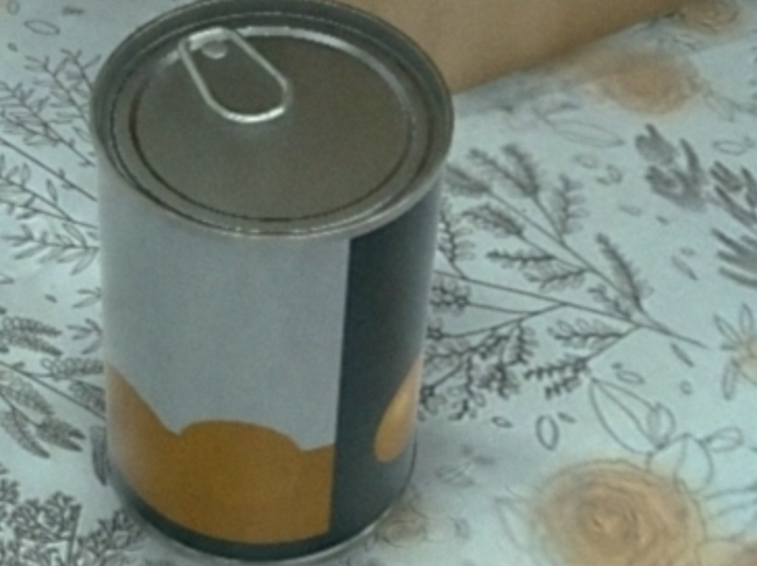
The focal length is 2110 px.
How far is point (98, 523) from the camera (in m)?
0.490
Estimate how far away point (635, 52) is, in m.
0.625
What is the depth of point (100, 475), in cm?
50.0
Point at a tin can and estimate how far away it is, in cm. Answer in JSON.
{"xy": [220, 318], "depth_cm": 42.5}
